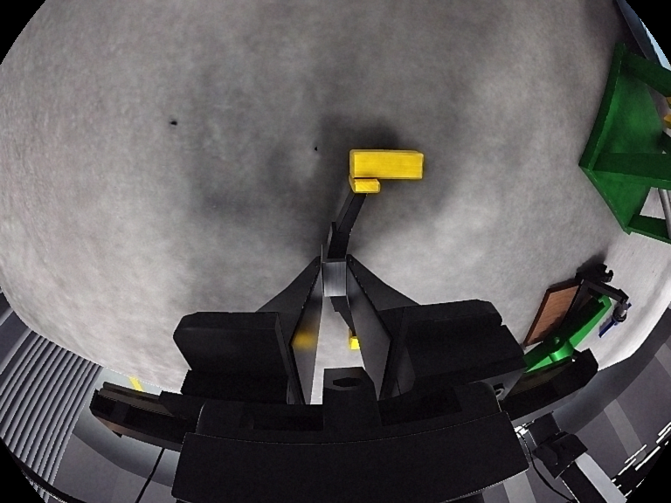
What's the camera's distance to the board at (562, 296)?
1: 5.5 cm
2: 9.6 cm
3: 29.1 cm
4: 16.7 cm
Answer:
4
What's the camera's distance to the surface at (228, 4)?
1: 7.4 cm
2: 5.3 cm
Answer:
1
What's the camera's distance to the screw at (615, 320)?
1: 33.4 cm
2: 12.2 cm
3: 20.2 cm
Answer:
3
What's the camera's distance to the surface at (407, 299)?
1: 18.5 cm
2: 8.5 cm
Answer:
2
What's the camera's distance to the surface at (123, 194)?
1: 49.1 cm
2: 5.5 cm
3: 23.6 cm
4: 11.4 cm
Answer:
4
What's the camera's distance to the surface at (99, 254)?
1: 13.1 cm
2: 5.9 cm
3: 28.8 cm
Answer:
1
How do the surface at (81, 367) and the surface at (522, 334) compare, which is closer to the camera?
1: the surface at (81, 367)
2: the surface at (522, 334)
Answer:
2
